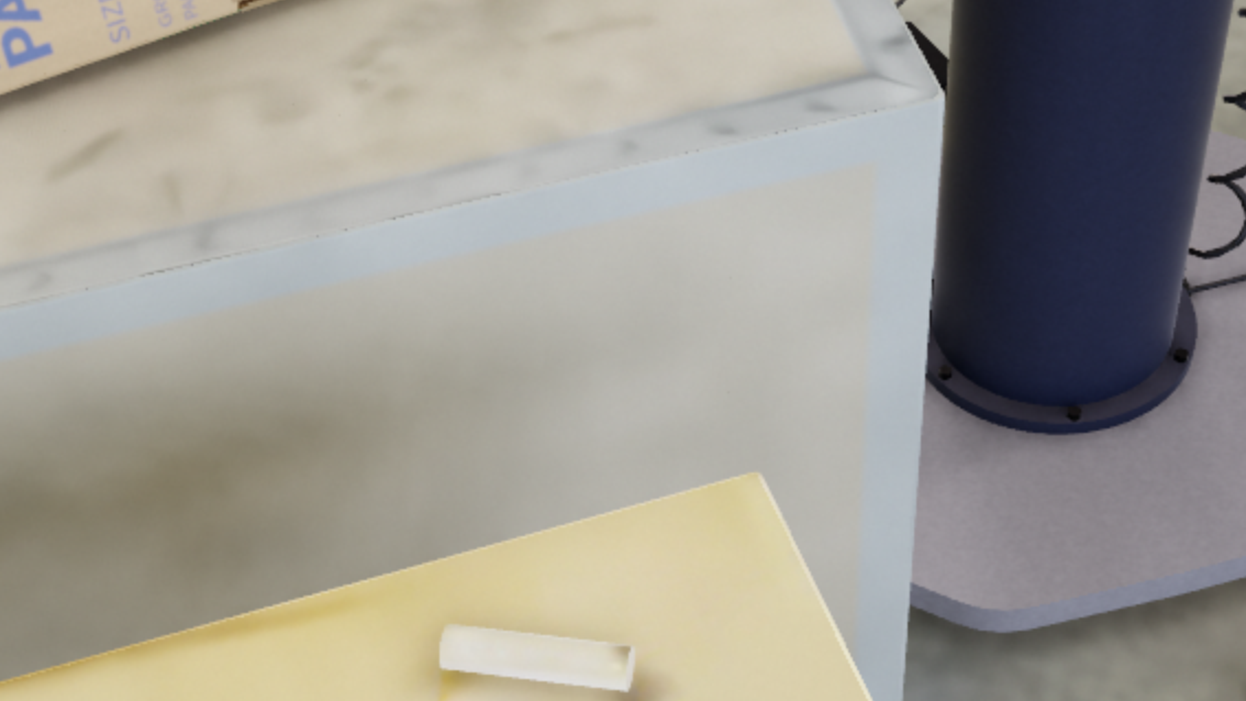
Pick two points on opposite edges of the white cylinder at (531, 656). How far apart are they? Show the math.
Actual size ≈ 6.0 cm
Endpoints: (439, 645), (632, 668)
Apparent size = sqrt((632 - 439)^2 + (668 - 645)^2) = 194 px
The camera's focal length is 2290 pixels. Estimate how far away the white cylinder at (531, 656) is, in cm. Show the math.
Depth = focal length * actual size / apparent size = 2290 * 6.0 / 194 = 70.8 cm
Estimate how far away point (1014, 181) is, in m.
1.53
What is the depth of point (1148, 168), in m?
1.50
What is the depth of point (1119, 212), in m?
1.53
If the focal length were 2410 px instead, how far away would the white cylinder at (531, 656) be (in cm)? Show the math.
Depth = focal length * actual size / apparent size = 2410 * 6.0 / 194 = 74.5 cm
